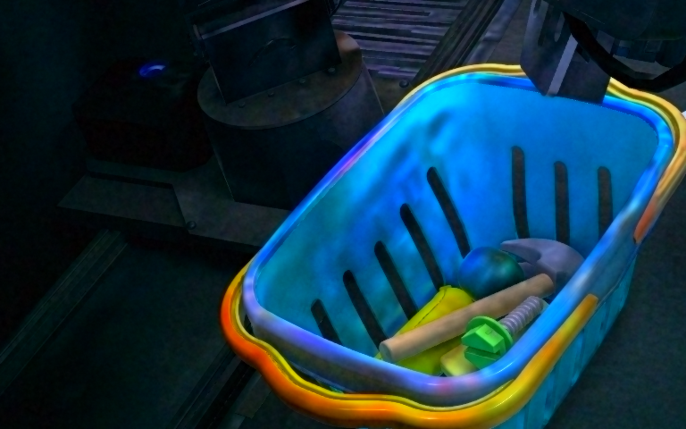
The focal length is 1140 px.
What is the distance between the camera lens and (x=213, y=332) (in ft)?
2.64

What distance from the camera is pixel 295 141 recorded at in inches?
30.87

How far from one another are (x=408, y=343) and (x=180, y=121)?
290 mm

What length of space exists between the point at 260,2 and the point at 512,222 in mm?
230

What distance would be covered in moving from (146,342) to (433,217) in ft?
0.75

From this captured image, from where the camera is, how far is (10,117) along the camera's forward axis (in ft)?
2.85

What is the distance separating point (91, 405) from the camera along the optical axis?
77.8cm

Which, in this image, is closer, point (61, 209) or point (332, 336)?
point (332, 336)

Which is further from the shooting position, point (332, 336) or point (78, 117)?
point (78, 117)

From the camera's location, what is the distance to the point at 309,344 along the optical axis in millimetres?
584

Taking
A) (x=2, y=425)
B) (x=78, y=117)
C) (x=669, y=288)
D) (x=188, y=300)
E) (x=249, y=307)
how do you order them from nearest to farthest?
(x=249, y=307) → (x=669, y=288) → (x=2, y=425) → (x=188, y=300) → (x=78, y=117)

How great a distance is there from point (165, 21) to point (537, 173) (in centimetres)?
42.4

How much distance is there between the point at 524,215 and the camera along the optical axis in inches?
32.05

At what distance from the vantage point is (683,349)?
689mm

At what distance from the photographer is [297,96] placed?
31.20 inches

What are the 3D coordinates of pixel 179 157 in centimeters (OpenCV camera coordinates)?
(-12.6, -4.4, 87.6)

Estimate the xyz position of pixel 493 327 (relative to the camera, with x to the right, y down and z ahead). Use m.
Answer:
(0.086, 0.065, 0.650)
